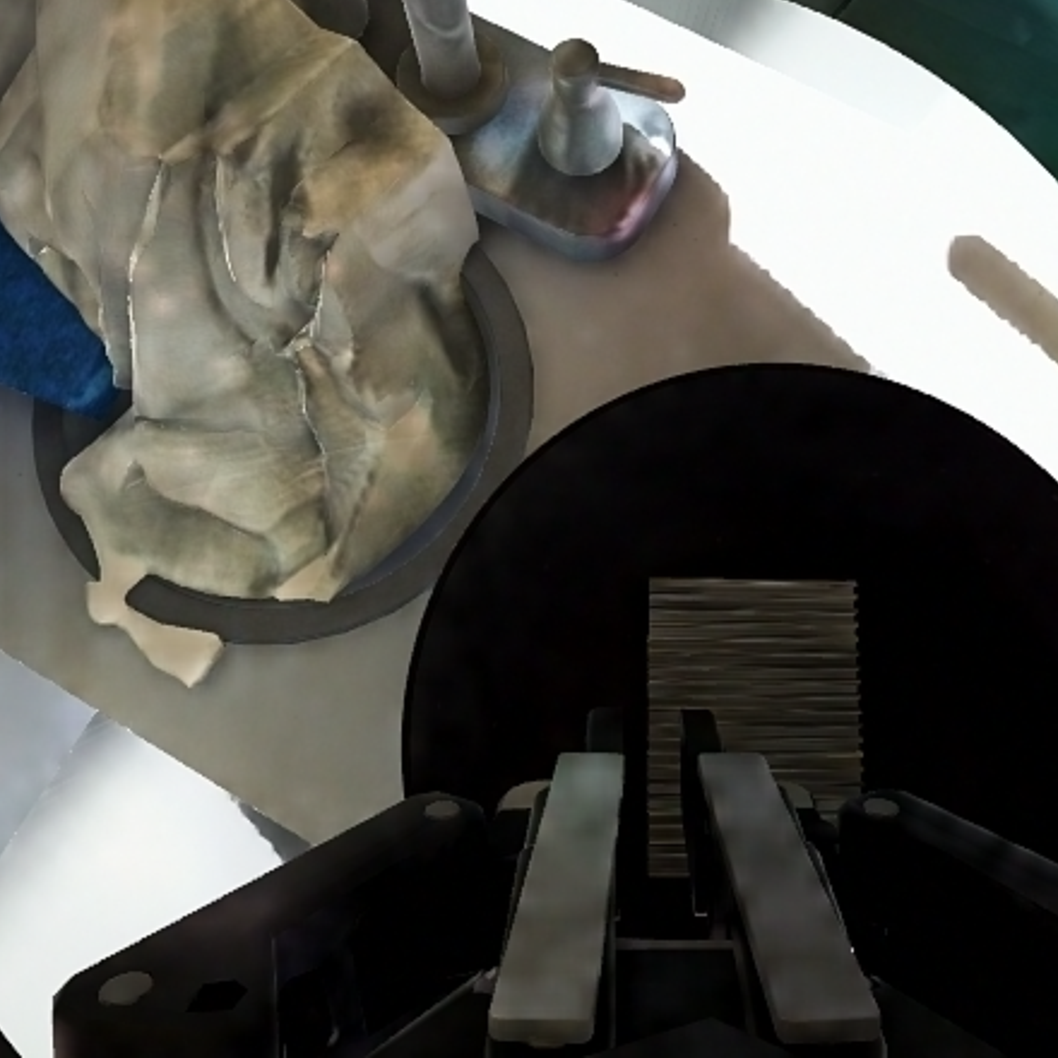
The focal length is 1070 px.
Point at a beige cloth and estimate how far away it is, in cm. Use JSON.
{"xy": [171, 232], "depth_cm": 29.6}
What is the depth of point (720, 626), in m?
0.293
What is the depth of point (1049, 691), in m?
0.273
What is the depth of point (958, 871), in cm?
13.5
